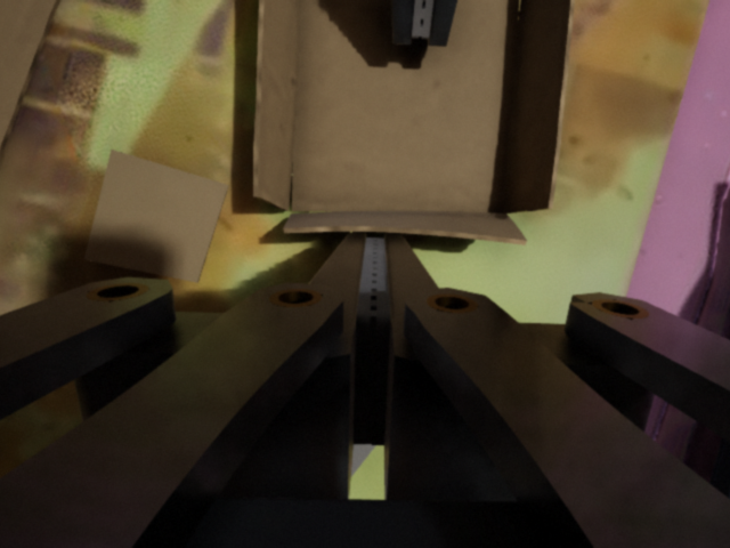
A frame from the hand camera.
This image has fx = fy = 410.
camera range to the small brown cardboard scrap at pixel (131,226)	125 millimetres
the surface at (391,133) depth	120 millimetres
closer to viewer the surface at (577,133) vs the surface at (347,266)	the surface at (347,266)
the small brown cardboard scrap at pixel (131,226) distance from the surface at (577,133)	140 millimetres
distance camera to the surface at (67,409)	130 millimetres
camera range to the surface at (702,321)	127 millimetres
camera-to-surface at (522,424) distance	26 millimetres
